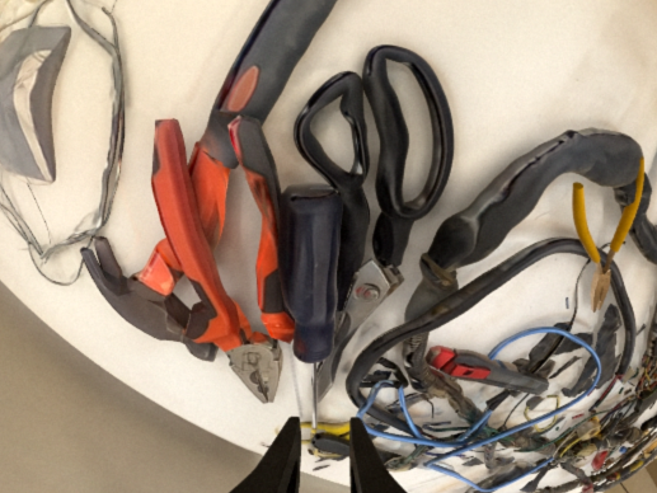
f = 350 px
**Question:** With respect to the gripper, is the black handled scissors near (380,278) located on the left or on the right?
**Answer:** right

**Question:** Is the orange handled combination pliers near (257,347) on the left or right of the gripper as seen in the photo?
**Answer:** left

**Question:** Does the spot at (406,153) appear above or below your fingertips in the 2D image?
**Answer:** Above.

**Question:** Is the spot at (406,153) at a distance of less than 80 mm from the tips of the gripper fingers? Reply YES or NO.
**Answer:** NO.

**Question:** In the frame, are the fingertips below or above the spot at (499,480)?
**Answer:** Above.

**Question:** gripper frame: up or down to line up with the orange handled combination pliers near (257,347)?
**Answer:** Down.

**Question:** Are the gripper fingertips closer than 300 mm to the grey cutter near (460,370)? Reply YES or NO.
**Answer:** YES.

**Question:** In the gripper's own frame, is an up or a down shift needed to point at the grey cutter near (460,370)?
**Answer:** Down.

